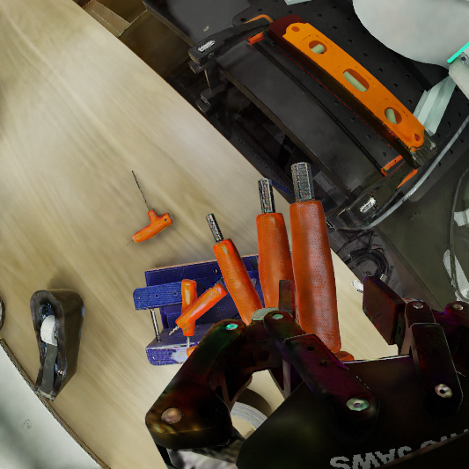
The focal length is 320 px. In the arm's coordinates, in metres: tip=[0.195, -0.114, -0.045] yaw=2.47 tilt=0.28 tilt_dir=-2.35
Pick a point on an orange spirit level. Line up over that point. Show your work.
Orange spirit level: pixel (300, 35)
Spot straight below the gripper: (326, 290)
Gap right in the image ≈ 0.017 m, after correcting for the viewing angle (in raw pixels, the point is left of the landing spot)
Gap up in the image ≈ 0.251 m
Image right, in the arm's axes = (cos(yaw), sin(yaw)) = (cos(2.47), sin(2.47)) = (-0.783, 0.622)
Image up, in the arm's axes = (-sin(yaw), cos(yaw)) = (-0.622, -0.783)
Move = gap right × image right + gap up × image up = 0.017 × (-0.783, 0.622) + 0.251 × (-0.622, -0.783) = (-0.169, -0.186) m
New position = tip + move = (0.195, -0.114) + (-0.169, -0.186) = (0.026, -0.300) m
Distance to move = √((-0.169)² + (-0.186)²) = 0.251 m
Already lined up (within 0.02 m)? 0.251 ≥ 0.02, so no
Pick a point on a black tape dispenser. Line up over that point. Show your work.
Black tape dispenser: pixel (53, 330)
Spot straight below the gripper: (326, 290)
Gap right in the image ≈ -0.319 m
Gap up in the image ≈ -0.067 m
Image right, in the arm's axes = (cos(yaw), sin(yaw)) = (cos(2.47), sin(2.47)) = (-0.783, 0.622)
Image up, in the arm's axes = (-sin(yaw), cos(yaw)) = (-0.622, -0.783)
Move = gap right × image right + gap up × image up = -0.319 × (-0.783, 0.622) + (-0.067) × (-0.622, -0.783) = (0.291, -0.146) m
New position = tip + move = (0.195, -0.114) + (0.291, -0.146) = (0.486, -0.260) m
Distance to move = √(0.291² + (-0.146)²) = 0.326 m
Already lined up (within 0.02 m)? 0.326 ≥ 0.02, so no
